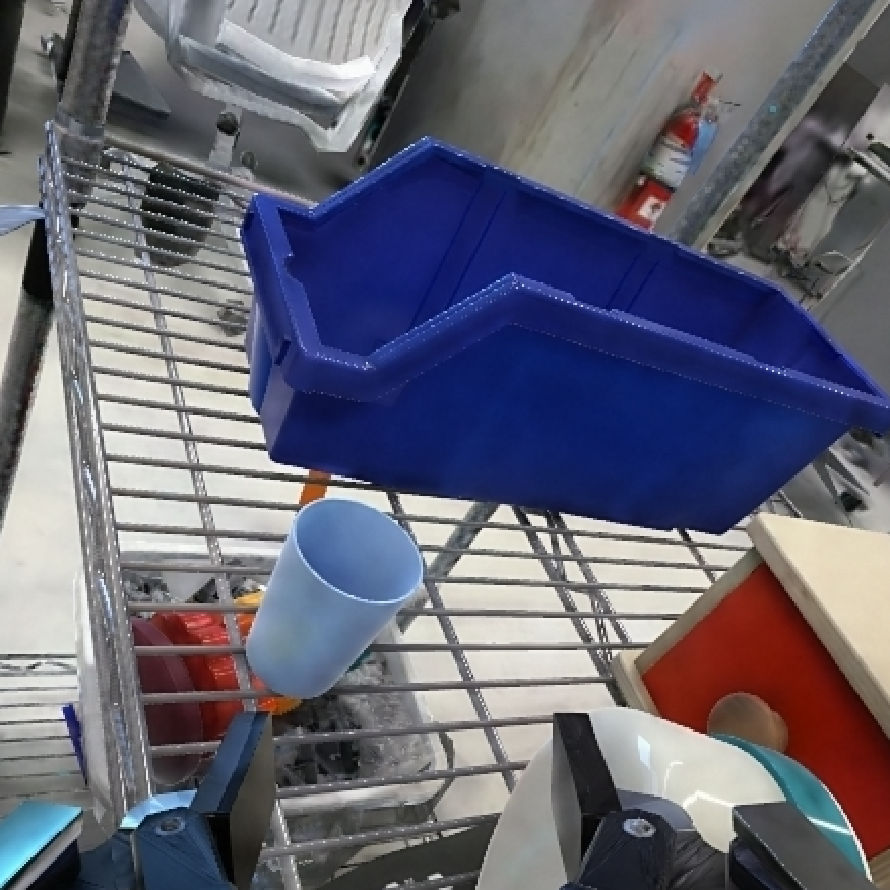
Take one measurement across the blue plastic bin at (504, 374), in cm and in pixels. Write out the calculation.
Actual size ≈ 17.3 cm
Edge pixels: (535, 507), (595, 207)
Size in the image = √((595 − 535)² + (507 − 207)²) = 306 px
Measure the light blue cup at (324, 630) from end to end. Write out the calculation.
Actual size ≈ 7.7 cm
Edge pixels: (298, 698), (374, 508)
Size in the image = √((374 − 298)² + (698 − 508)²) = 205 px
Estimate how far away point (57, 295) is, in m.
0.45
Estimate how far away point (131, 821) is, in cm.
14.1
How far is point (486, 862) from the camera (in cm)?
28.3
